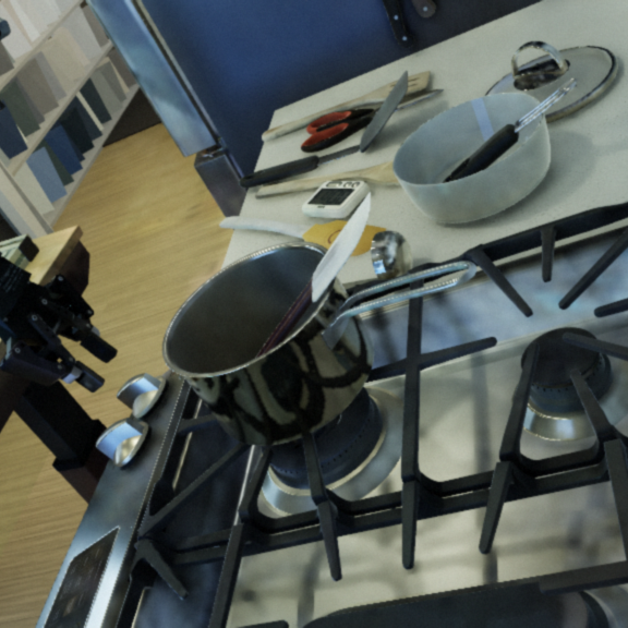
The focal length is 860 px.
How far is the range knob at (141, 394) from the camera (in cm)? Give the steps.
Real span ≈ 5.1 cm
Opposite edges: (128, 407), (161, 375)
Span in the image = sqrt((161 - 128)^2 + (407 - 375)^2) = 46 px
Depth = focal length * real span / span in the image = 860 * 5.1 / 46 = 95.3 cm
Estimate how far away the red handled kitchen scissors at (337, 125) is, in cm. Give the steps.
Real span ≈ 11.4 cm
Opposite edges: (303, 143), (371, 109)
Span in the image = sqrt((371 - 303)^2 + (143 - 109)^2) = 76 px
Depth = focal length * real span / span in the image = 860 * 11.4 / 76 = 129.0 cm
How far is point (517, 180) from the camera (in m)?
0.905
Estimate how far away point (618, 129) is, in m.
0.958
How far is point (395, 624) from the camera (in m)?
0.598
